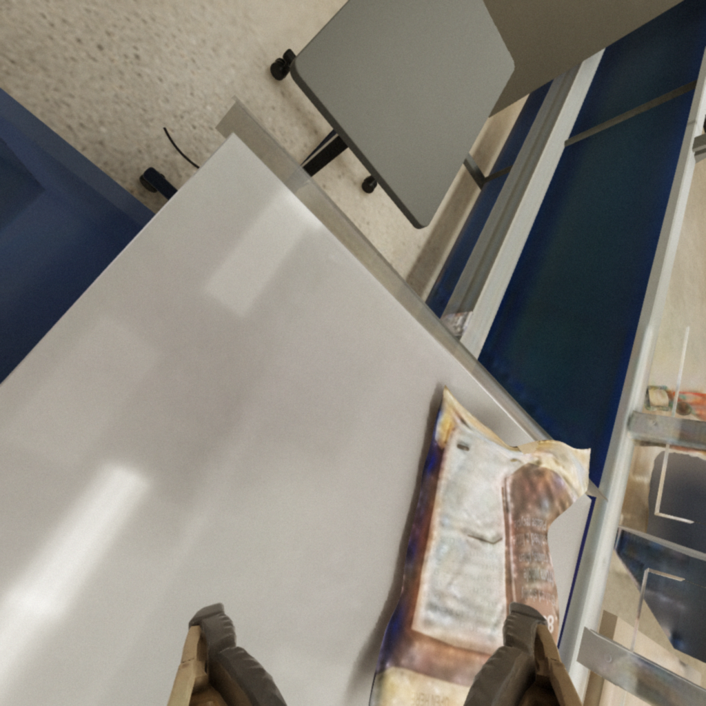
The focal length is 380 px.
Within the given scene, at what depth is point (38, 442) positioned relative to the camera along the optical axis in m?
0.189

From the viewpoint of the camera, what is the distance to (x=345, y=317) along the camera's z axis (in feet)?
0.978

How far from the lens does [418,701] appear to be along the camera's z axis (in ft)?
0.894

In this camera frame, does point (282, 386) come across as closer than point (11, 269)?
Yes

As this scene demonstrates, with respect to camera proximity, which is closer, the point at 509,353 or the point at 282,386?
the point at 282,386

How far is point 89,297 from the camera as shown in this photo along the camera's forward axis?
0.203m

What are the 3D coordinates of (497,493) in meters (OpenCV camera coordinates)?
(0.117, 0.115, 0.310)

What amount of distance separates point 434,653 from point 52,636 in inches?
9.60

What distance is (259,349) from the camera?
25.7 centimetres

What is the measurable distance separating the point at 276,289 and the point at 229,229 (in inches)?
1.90

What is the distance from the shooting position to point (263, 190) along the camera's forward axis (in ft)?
0.857

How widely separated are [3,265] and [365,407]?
1.184 feet

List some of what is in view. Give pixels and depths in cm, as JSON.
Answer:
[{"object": "laptop table", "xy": [393, 83], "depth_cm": 67.7}]

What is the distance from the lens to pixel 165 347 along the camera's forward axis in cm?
22.3

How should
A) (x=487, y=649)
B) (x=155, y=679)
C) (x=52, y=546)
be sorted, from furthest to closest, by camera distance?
(x=487, y=649) → (x=155, y=679) → (x=52, y=546)

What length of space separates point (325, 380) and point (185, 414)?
99 mm

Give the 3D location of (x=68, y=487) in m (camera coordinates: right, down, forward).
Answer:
(-0.145, 0.068, 0.195)

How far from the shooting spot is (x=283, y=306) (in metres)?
0.268
